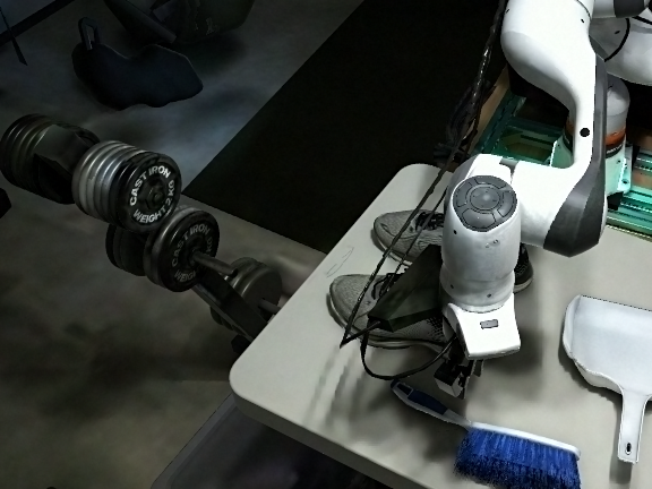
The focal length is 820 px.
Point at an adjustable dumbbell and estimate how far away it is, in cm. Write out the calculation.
Pixel: (181, 250)
Edge pixels: (117, 267), (219, 237)
Size in the image = √((219 − 117)² + (267 − 237)²) = 106 px
Real size ≈ 19.2 cm
Depth = focal length × real size ÷ size in the image = 820 × 19.2 ÷ 106 = 148.5 cm
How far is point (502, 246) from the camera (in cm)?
87.6
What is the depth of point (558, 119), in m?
1.935
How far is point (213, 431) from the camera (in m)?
1.900
